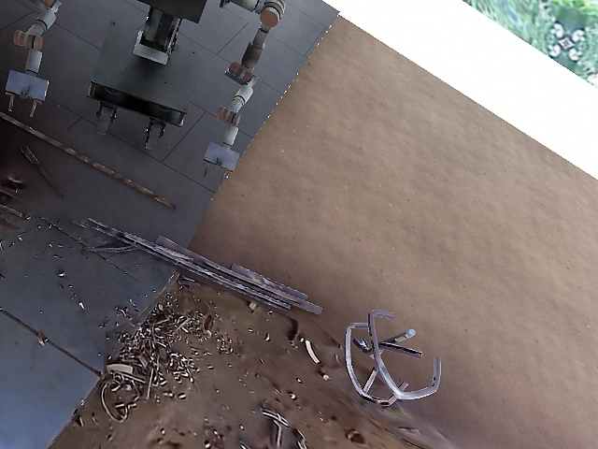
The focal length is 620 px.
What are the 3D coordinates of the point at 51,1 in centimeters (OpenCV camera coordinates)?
(-107.2, -96.7, 270.0)

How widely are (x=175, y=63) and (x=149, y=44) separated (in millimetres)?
162

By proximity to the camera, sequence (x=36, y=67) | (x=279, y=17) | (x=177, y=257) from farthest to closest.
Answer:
1. (x=177, y=257)
2. (x=279, y=17)
3. (x=36, y=67)

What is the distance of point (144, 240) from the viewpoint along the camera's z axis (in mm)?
2920

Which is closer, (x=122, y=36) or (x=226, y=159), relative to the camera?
(x=226, y=159)

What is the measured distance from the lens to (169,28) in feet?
10.272

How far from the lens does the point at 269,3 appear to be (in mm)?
2735

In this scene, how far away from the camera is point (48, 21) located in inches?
103.13

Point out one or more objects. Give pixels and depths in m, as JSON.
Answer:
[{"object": "long strip", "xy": [134, 242], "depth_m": 2.872}]

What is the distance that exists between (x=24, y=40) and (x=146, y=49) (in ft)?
2.589

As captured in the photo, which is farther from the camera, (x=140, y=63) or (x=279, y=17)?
(x=140, y=63)

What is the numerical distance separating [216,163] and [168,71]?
71.8 cm

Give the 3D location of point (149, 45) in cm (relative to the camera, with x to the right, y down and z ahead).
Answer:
(-76.0, -90.7, 315.5)

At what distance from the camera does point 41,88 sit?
2513 mm

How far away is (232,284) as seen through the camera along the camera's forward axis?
298.8 centimetres

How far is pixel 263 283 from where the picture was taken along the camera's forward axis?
310.5 cm

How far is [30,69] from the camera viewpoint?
8.184ft

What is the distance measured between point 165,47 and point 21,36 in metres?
0.826
